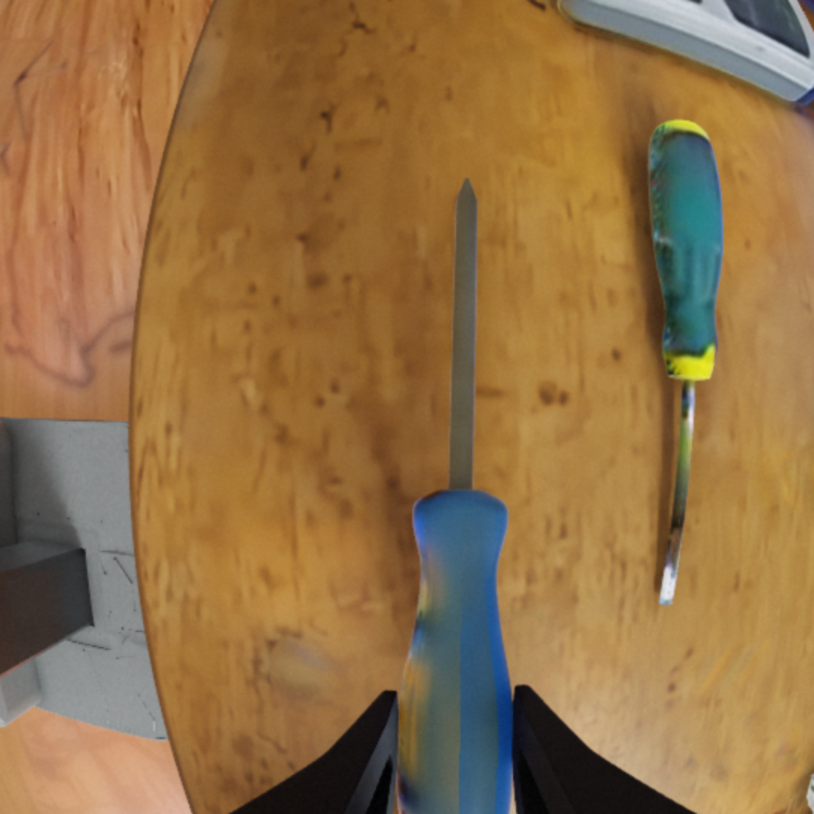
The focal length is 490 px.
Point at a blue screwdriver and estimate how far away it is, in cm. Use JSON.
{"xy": [458, 792], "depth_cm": 8.1}
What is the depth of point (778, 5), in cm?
14.6
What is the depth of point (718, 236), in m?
0.134
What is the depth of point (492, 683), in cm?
8.9
